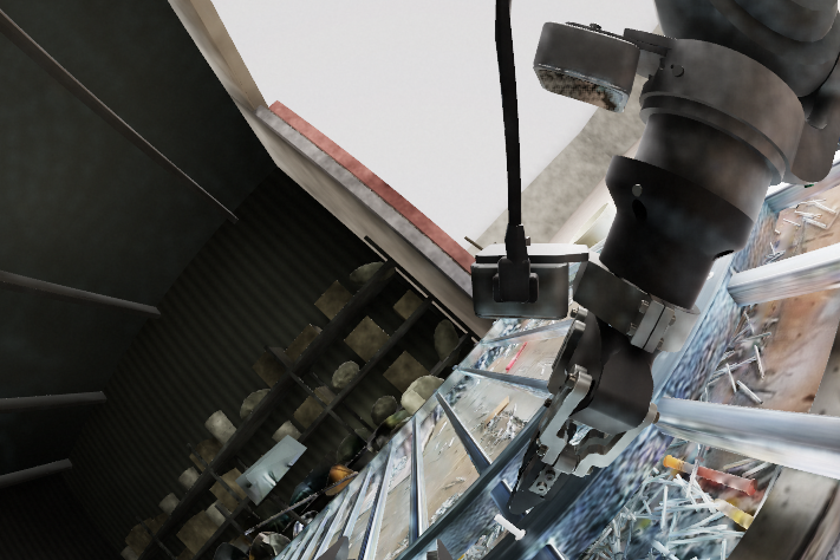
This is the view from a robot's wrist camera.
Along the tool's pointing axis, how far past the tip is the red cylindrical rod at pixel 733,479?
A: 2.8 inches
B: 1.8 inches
A: 2.8 inches
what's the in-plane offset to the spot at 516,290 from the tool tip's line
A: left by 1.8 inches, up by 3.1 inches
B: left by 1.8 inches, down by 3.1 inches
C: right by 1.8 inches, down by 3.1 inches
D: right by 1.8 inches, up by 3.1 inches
D: right by 1.8 inches, up by 3.1 inches
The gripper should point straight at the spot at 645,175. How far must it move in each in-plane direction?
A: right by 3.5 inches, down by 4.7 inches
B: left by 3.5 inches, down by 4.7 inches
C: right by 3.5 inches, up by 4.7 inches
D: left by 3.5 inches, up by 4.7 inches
C: right by 3.5 inches, up by 4.7 inches
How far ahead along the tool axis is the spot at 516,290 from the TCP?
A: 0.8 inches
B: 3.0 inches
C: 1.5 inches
C: 1.5 inches
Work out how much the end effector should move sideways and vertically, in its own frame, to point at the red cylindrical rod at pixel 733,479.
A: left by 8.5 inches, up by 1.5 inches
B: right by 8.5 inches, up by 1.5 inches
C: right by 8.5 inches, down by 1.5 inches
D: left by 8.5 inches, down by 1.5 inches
C: right by 8.5 inches, down by 1.5 inches
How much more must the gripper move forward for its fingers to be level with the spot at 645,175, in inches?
0.4 inches
